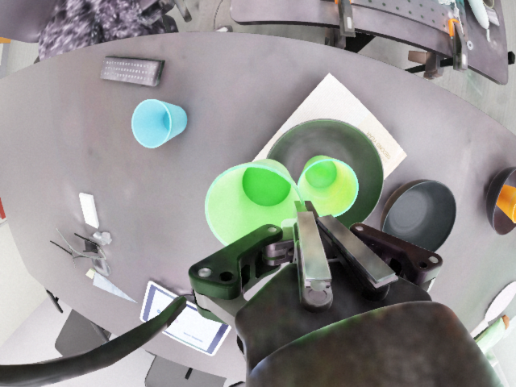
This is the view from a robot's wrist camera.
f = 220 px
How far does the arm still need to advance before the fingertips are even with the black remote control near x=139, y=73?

25 cm.

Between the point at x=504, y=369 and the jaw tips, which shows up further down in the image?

The point at x=504, y=369.

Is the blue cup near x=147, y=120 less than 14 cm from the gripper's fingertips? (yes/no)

No.

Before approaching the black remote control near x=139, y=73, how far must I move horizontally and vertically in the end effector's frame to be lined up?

Left by 27 cm; up by 17 cm.

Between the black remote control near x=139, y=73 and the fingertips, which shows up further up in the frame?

The black remote control near x=139, y=73.

